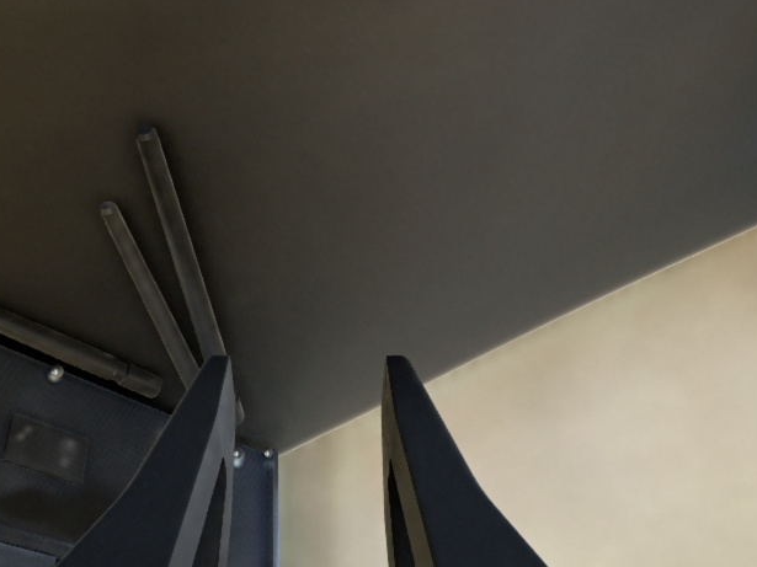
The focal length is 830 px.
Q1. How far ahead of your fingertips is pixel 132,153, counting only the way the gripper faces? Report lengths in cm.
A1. 18.1

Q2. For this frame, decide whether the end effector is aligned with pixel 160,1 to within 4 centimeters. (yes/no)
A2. no

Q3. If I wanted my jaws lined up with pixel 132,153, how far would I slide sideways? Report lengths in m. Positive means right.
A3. -0.070

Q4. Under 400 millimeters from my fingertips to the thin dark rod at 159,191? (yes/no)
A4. yes

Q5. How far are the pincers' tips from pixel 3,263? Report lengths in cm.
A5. 27.7

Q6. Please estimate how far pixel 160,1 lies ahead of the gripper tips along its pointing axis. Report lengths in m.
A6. 0.174

